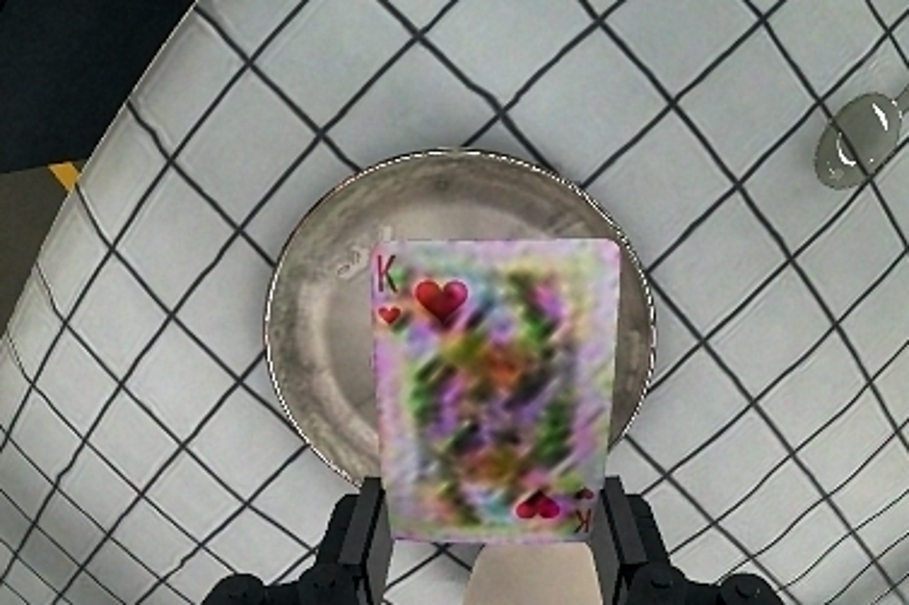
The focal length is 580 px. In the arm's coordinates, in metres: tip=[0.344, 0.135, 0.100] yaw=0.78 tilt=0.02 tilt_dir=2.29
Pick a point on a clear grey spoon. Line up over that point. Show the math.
Clear grey spoon: at (869, 145)
Where the gripper would land: (491, 403)
Offset right in the image: about 0.147 m
Offset up in the image: about 0.100 m
Image right, in the arm's axes = (cos(yaw), sin(yaw)) = (cos(0.78), sin(0.78)) = (0.711, 0.703)
Image up, in the arm's axes = (-sin(yaw), cos(yaw)) = (-0.703, 0.711)
Move = offset right * image right + offset up * image up = 0.147 * (0.711, 0.703) + 0.100 * (-0.703, 0.711) = (0.034, 0.174) m
Goal = tip + move = (0.344, 0.135) + (0.034, 0.174) = (0.378, 0.309) m
Length of the move = sqrt(0.034^2 + 0.174^2) = 0.177 m
Already lined up (within 0.02 m)? 0.177 >= 0.02, so no
